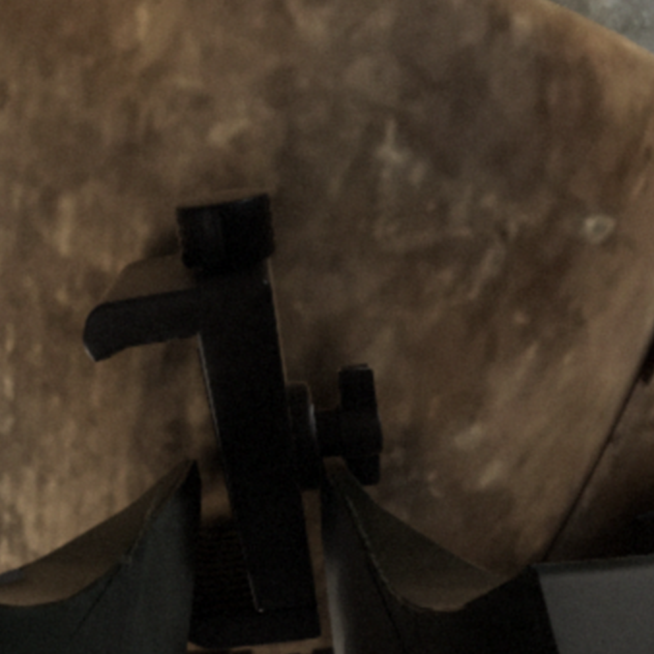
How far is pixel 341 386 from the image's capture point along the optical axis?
0.123 metres

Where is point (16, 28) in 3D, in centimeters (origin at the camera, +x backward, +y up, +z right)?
(-10.5, 6.1, -5.9)

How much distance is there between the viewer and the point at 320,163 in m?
0.123

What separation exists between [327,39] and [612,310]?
0.091 metres

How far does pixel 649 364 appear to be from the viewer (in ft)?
0.504

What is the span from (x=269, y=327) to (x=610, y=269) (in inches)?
3.41

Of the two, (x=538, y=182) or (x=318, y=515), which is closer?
(x=538, y=182)

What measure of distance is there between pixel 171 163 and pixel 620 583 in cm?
11.1

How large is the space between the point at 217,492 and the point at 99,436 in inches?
1.26

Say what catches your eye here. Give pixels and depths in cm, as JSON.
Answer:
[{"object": "black phone clamp", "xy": [258, 411], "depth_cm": 10.8}]

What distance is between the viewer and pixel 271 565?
120mm

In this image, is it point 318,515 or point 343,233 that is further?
point 318,515

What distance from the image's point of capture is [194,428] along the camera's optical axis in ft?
0.463

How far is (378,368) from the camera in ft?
0.464

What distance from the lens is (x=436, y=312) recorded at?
0.138 metres

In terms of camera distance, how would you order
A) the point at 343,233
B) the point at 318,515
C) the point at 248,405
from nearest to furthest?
the point at 248,405 < the point at 343,233 < the point at 318,515

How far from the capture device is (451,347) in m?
0.142

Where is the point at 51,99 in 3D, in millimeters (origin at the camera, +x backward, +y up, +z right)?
(-112, 46, -53)
